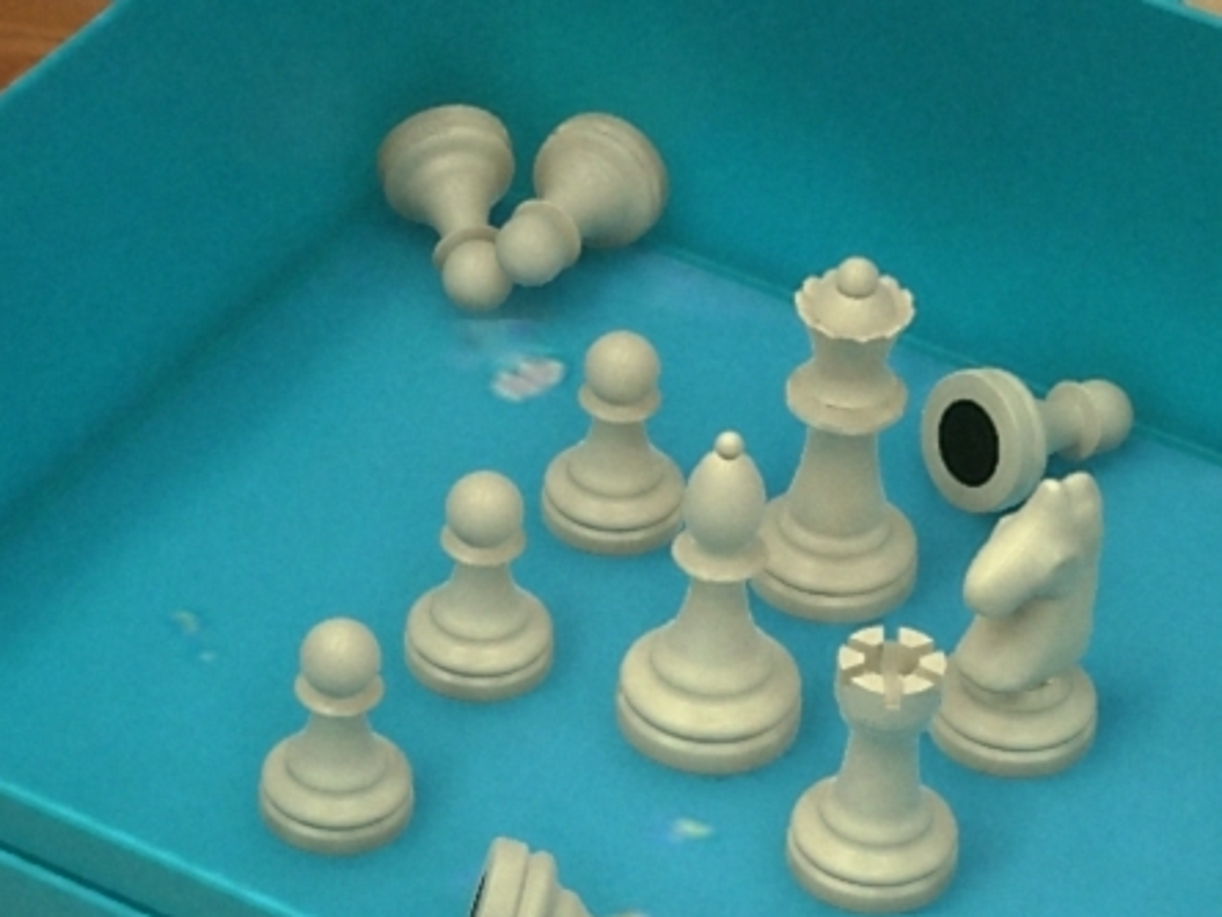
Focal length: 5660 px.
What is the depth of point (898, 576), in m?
0.62
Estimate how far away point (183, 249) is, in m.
0.65
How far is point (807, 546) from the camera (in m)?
0.62
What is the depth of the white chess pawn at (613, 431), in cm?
66.3
